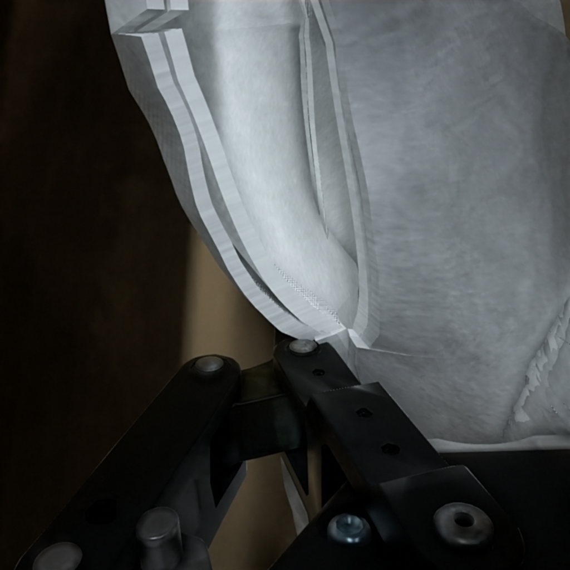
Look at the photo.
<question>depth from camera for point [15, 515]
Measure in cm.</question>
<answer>About 26.5 cm.</answer>
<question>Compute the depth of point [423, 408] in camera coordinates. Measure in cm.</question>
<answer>About 11.8 cm.</answer>
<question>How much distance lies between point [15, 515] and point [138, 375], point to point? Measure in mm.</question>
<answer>About 81 mm.</answer>
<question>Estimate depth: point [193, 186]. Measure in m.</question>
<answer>About 0.108 m.</answer>
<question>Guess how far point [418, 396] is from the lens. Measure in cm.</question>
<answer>About 11.7 cm.</answer>
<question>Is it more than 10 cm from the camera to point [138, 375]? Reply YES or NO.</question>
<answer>YES.</answer>
